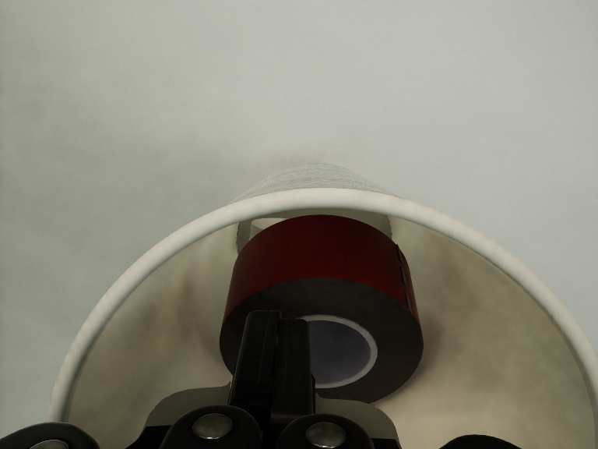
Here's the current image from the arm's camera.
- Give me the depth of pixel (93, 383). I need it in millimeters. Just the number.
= 86
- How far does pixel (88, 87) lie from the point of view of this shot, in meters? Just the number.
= 0.198
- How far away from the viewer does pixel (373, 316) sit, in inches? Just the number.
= 5.0
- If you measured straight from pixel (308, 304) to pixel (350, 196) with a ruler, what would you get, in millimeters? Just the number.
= 60
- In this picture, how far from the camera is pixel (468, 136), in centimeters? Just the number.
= 20.0
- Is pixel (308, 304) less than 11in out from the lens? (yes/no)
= yes
